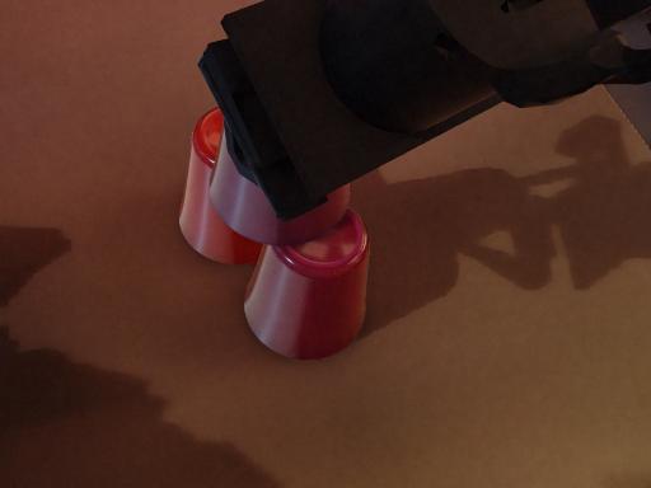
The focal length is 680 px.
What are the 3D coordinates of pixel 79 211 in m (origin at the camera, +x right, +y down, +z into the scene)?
(-0.161, -0.021, 0.445)

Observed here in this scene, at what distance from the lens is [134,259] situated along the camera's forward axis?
1.413 feet

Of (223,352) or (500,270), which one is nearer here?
(223,352)

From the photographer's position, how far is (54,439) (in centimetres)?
36.5

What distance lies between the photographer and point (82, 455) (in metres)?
0.362

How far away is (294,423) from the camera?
1.267 feet

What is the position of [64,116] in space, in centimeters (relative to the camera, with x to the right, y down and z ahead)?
(-18.7, -9.2, 48.7)

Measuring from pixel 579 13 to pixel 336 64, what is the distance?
0.073 m

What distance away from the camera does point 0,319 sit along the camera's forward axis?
398mm

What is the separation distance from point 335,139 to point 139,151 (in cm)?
28.9

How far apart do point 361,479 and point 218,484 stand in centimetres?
7.8

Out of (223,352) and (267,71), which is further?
(223,352)

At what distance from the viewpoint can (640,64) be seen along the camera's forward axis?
0.561 ft

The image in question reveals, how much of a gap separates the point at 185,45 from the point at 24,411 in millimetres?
308

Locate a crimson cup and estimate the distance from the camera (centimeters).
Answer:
[312, 304], 36.5 centimeters

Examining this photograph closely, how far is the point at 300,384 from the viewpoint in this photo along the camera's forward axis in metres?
0.399

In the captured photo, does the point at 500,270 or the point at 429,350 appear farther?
the point at 500,270

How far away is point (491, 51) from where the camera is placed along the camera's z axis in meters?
0.170
